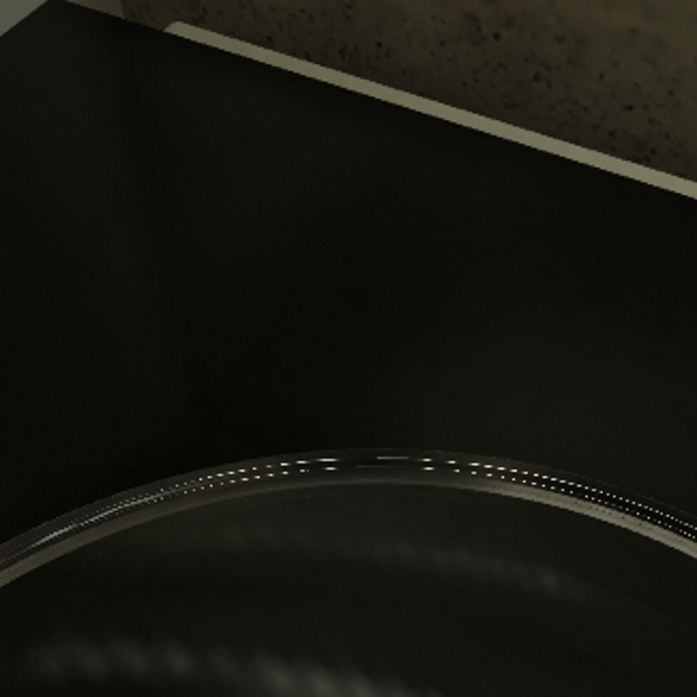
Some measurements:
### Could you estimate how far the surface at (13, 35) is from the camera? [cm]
Approximately 37.5 centimetres.

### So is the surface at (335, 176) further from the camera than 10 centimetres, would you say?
Yes

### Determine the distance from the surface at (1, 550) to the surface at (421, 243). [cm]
approx 14.7 centimetres

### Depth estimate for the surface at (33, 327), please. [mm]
I'd estimate 293 millimetres.

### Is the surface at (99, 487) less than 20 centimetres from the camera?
No

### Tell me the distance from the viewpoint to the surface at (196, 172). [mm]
328 millimetres or so.

